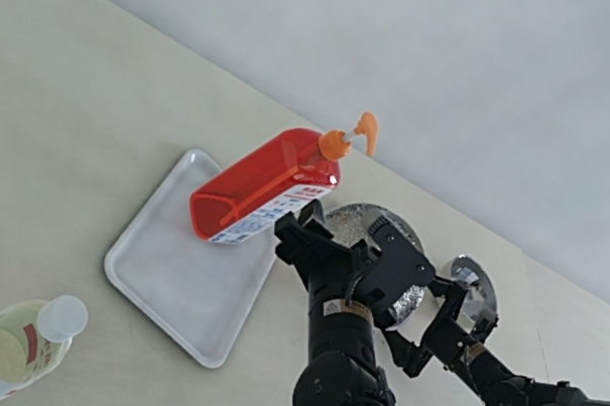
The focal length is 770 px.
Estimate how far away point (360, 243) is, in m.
0.815
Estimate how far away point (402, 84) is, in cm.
128.0
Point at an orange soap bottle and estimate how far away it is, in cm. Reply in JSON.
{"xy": [245, 193], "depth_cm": 94.3}
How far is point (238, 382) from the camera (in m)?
0.938
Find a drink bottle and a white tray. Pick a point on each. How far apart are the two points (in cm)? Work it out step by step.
Drink bottle: pixel (41, 343), depth: about 57.2 cm
White tray: pixel (157, 269), depth: about 92.3 cm
Offset in the image plane: about 3.6 cm
Depth offset = 92.3 - 57.2 = 35.1 cm
Total distance = sqrt(offset in the image plane^2 + depth offset^2) = sqrt(3.6^2 + 35.1^2) = 35.3 cm
